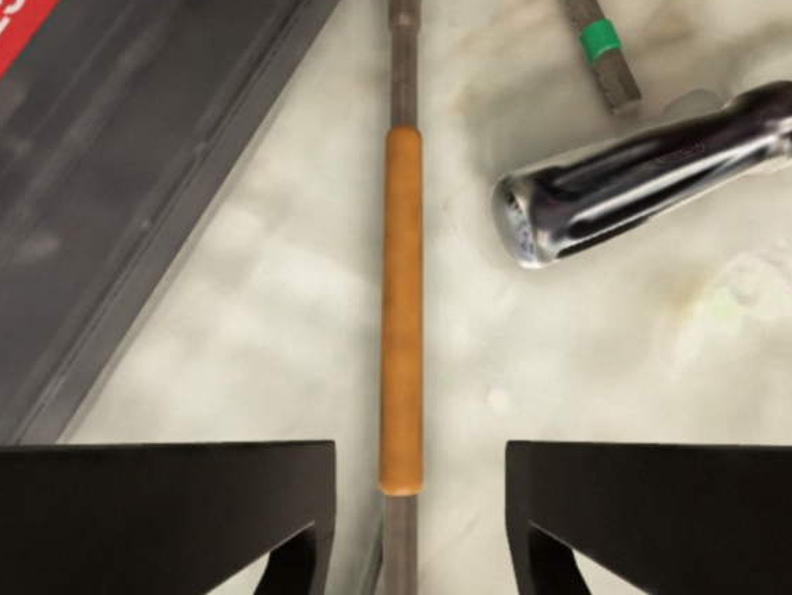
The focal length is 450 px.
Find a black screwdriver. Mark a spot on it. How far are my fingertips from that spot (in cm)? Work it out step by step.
Where the fingertips would meet: pixel (420, 482), depth ≈ 7.4 cm
Black screwdriver: pixel (721, 141), depth ≈ 11.6 cm
Ahead = object depth − fingertip depth = 11.6 − 7.4 = 4.2 cm
Right of the fingertips ≈ 7.8 cm
Down from the fingertips ≈ -6.8 cm
Distance = √(ahead² + right² + down²) = √(4.2² + 7.8² + (-6.8)²) = 11.2 cm
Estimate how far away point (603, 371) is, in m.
0.13
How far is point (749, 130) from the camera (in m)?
0.12
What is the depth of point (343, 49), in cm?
14.9
